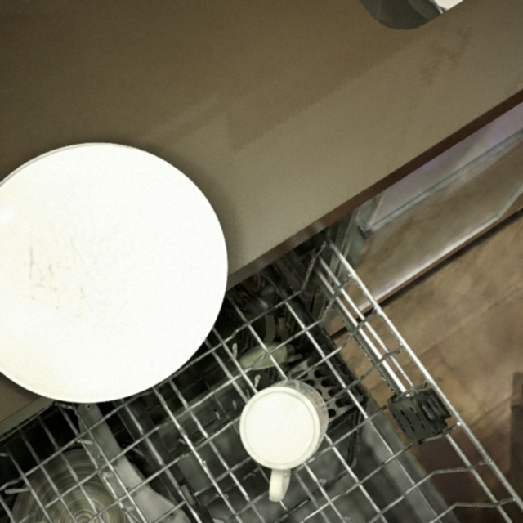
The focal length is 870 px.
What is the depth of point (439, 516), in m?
0.94
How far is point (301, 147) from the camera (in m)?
0.71
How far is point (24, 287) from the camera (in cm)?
65.6
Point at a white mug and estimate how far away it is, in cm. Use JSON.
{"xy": [275, 425], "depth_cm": 86.5}
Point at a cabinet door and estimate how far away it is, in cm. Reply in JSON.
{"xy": [391, 240], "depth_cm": 101.6}
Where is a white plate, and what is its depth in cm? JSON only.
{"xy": [97, 272], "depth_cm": 65.8}
